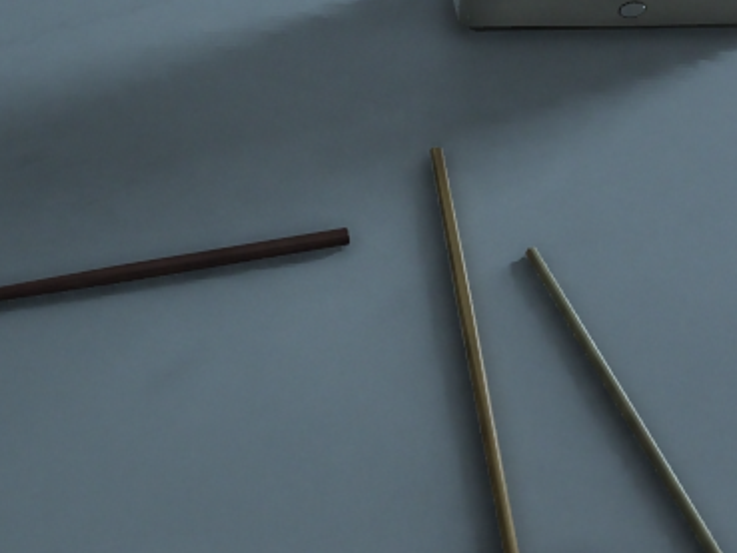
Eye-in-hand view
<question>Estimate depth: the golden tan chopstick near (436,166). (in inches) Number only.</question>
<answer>12.3</answer>
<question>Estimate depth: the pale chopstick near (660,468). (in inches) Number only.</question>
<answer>9.0</answer>
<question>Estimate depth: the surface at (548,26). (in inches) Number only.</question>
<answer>15.2</answer>
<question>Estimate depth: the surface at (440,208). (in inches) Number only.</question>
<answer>11.8</answer>
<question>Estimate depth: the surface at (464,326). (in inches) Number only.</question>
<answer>10.3</answer>
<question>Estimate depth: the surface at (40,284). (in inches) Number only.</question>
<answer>10.9</answer>
